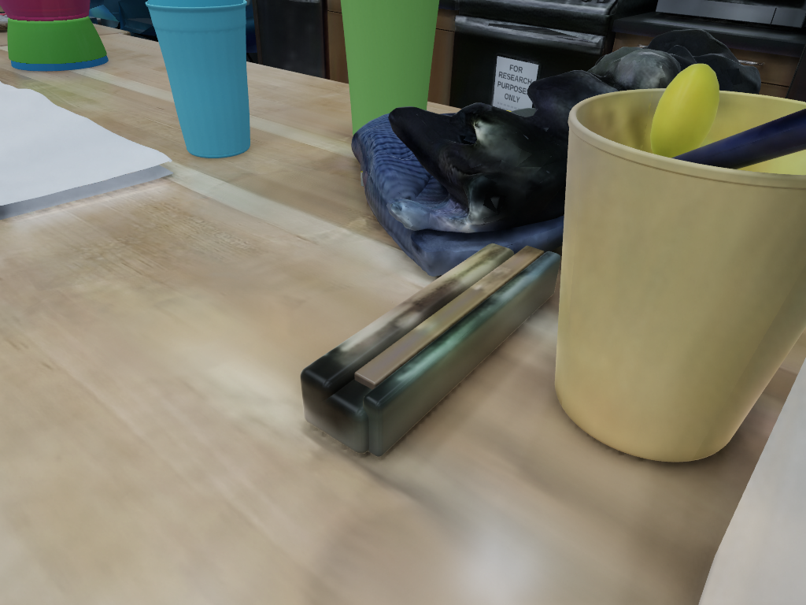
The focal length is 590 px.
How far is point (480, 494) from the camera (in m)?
0.210
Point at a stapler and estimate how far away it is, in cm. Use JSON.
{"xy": [348, 385], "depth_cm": 22.4}
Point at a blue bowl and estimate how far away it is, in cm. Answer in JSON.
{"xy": [82, 64], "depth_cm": 78.4}
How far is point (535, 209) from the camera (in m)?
0.333
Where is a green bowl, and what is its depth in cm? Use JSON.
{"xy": [74, 40], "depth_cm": 77.1}
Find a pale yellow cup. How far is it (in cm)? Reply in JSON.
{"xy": [690, 276], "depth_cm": 17.3}
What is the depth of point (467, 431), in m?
0.236
